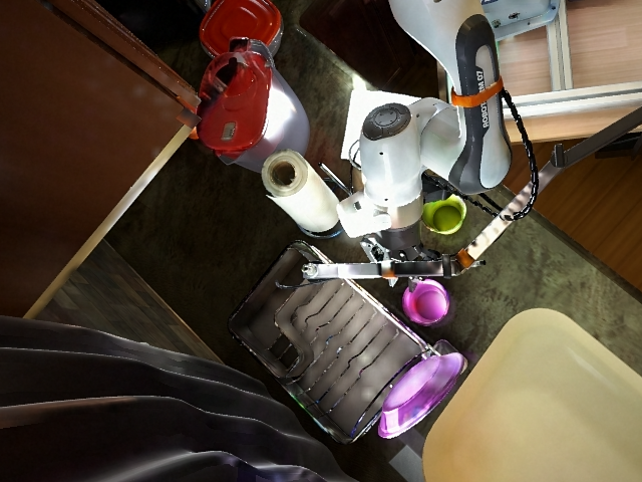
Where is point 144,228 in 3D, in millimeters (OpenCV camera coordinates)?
(-386, -27, 1485)

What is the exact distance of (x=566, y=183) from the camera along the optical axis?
213.8cm

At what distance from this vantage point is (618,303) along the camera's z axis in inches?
47.34

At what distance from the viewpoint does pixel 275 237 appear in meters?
1.40

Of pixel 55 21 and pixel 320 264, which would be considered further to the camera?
pixel 320 264

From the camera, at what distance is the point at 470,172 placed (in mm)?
927

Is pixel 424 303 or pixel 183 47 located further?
pixel 183 47

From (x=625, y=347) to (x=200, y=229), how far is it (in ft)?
2.83

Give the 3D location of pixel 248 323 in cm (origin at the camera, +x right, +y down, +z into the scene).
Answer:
(-14.4, 16.4, 134.2)

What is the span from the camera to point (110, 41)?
0.72 m

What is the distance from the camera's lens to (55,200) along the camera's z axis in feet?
2.64

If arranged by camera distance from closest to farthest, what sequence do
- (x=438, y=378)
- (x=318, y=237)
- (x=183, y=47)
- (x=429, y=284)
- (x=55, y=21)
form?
(x=55, y=21) → (x=438, y=378) → (x=429, y=284) → (x=318, y=237) → (x=183, y=47)

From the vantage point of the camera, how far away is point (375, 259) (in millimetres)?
1158

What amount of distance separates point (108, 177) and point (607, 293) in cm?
87.6

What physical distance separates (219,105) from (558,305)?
70.4cm

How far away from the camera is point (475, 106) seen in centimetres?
87.4

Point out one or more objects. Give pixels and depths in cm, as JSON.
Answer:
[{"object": "paper towel roll", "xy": [304, 202], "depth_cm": 114.5}, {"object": "purple cup", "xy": [421, 311], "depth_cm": 129.1}, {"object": "purple bowl", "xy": [404, 393], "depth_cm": 106.6}]

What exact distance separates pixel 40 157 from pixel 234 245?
2.307ft
